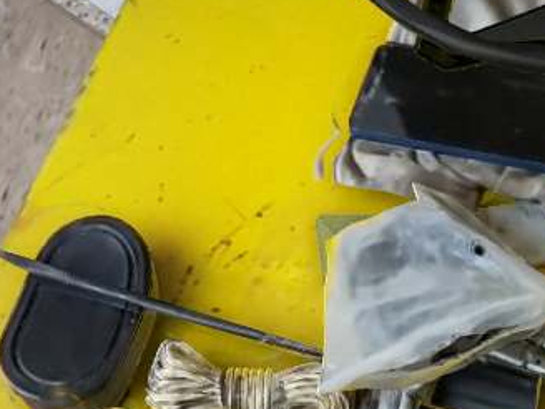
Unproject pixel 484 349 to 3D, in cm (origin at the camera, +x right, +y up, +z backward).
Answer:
(9.9, -6.8, -67.0)

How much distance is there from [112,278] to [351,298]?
152 mm

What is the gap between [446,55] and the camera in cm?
47.5

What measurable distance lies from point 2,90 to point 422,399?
38.52 inches

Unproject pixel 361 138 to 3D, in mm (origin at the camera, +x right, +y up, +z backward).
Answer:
(51, 38, -824)

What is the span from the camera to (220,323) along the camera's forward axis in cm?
74.3

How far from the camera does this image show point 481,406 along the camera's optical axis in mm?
710

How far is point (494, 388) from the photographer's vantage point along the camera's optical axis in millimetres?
712

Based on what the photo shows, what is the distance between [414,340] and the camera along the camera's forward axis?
64.5cm

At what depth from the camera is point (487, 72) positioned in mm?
834

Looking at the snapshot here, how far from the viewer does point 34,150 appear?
5.018ft

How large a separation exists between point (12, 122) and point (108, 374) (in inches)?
34.29

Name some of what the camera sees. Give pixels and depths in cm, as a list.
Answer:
- translucent plastic bag [439,290]: 66.4 cm

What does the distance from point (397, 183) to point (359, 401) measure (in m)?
0.137

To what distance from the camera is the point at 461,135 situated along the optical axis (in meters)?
0.808
